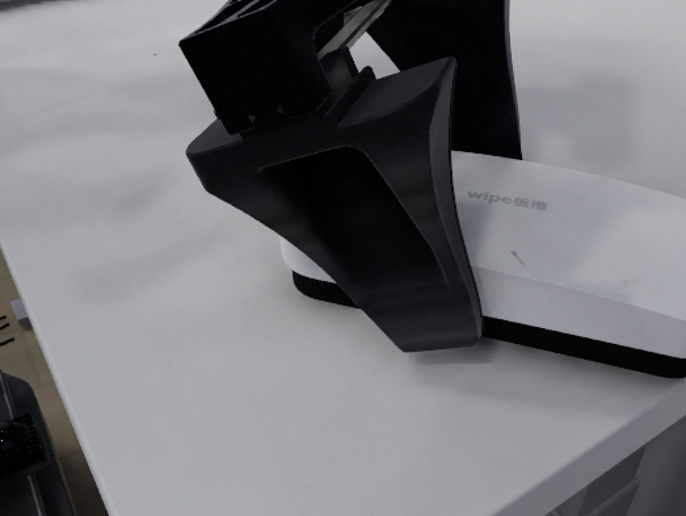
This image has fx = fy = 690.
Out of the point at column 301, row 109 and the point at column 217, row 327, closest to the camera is the point at column 301, row 109.
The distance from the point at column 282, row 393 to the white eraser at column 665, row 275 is 106 mm.
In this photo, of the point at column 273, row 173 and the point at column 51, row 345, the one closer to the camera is the point at column 273, row 173.
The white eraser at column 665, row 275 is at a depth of 178 mm.
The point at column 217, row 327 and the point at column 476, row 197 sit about 85 mm from each other.
